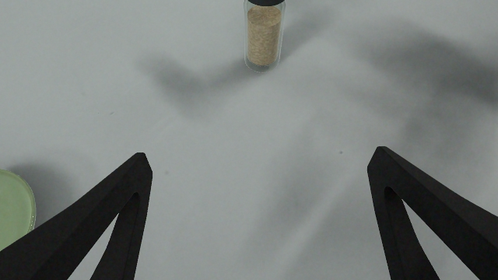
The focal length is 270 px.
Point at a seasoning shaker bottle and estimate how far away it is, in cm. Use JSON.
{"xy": [258, 26], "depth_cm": 23.6}
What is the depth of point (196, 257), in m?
0.198
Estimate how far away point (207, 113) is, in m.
0.262
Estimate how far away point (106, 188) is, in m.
0.079
